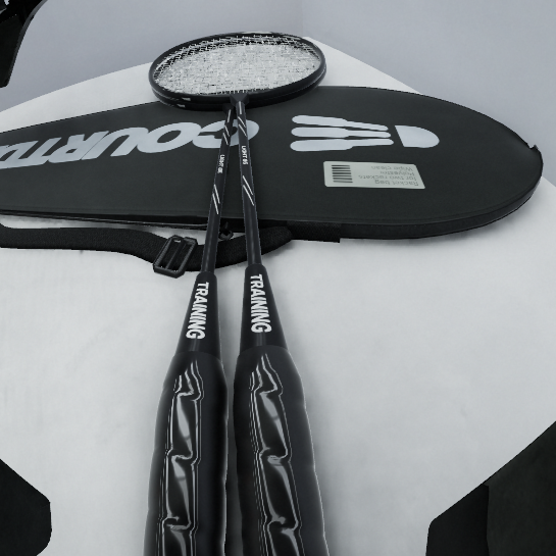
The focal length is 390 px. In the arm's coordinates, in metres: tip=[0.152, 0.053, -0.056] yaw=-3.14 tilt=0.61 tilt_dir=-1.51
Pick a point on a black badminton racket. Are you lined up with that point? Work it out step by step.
Black badminton racket: at (291, 525)
Spot straight below the gripper: (248, 542)
Gap right in the picture ≈ 0.013 m
Gap up in the picture ≈ 0.005 m
Picture right, in the arm's axes = (cos(yaw), sin(yaw)) = (cos(-3.14), sin(-3.14)) = (-1.000, -0.002)
Picture up, in the arm's axes = (-sin(yaw), cos(yaw)) = (0.002, -1.000)
Move = gap right · picture right + gap up · picture up = 0.013 · (-1.000, -0.002) + 0.005 · (0.002, -1.000) = (-0.013, -0.005) m
Goal = tip + move = (0.152, 0.053) + (-0.013, -0.005) = (0.139, 0.048) m
Length of the move = √((-0.013)² + (-0.005)²) = 0.014 m
Lined up (within 0.02 m)? 0.014 < 0.02, so yes
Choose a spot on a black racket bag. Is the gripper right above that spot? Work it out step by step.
Black racket bag: at (133, 160)
Spot straight below the gripper: (248, 542)
Gap right in the picture ≈ -0.102 m
Gap up in the picture ≈ 0.248 m
Picture right, in the arm's axes = (cos(yaw), sin(yaw)) = (cos(-3.14), sin(-3.14)) = (-1.000, -0.002)
Picture up, in the arm's axes = (-sin(yaw), cos(yaw)) = (0.002, -1.000)
Move = gap right · picture right + gap up · picture up = -0.102 · (-1.000, -0.002) + 0.248 · (0.002, -1.000) = (0.102, -0.248) m
Goal = tip + move = (0.152, 0.053) + (0.102, -0.248) = (0.254, -0.195) m
Length of the move = √(0.102² + (-0.248)²) = 0.268 m
Lined up (within 0.02 m)? 0.268 ≥ 0.02, so no
